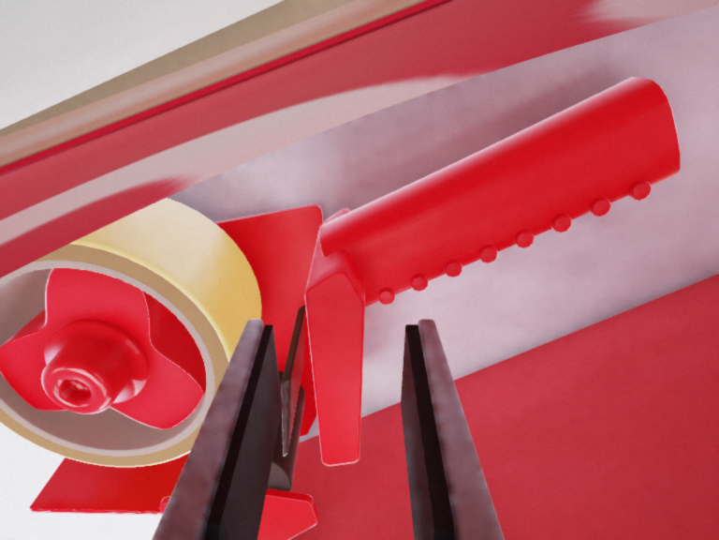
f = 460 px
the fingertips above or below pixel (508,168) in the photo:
below
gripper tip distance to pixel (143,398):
7.9 cm
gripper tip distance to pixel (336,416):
3.6 cm
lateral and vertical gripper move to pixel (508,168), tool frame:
right 4.6 cm, up 4.2 cm
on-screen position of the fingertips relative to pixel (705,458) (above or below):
above
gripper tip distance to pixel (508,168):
7.1 cm
